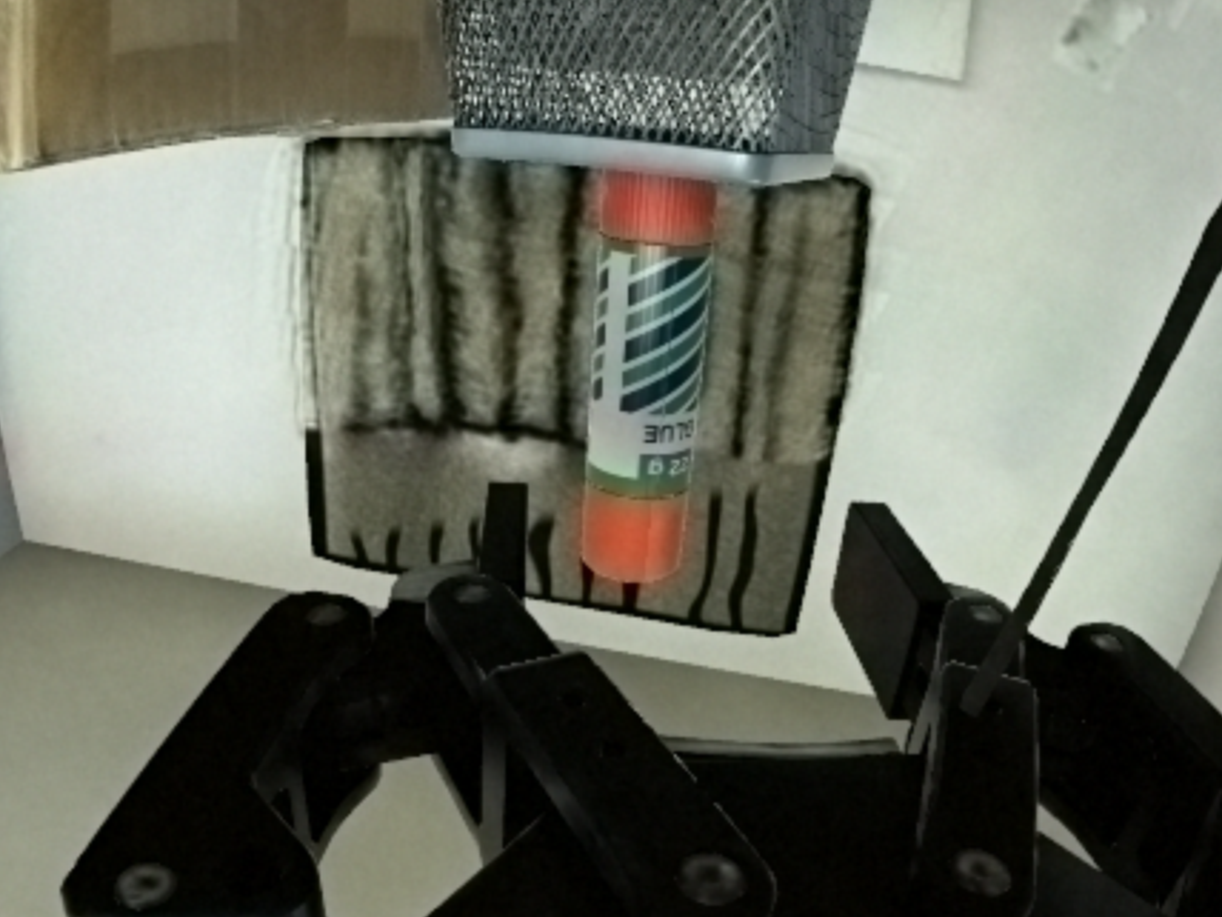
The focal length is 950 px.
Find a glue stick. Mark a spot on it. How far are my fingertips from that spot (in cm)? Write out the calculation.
Where the fingertips would meet: at (684, 533), depth ≈ 17.2 cm
Glue stick: at (663, 329), depth ≈ 20.2 cm
Forward = object depth − fingertip depth = 20.2 − 17.2 = 3.0 cm
Right of the fingertips ≈ 0.2 cm
Down from the fingertips ≈ -4.7 cm
Total distance = √(forward² + right² + down²) = √(3.0² + 0.2² + (-4.7)²) = 5.6 cm
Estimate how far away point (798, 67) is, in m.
0.15
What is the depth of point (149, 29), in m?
0.20
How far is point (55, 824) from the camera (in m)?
1.80
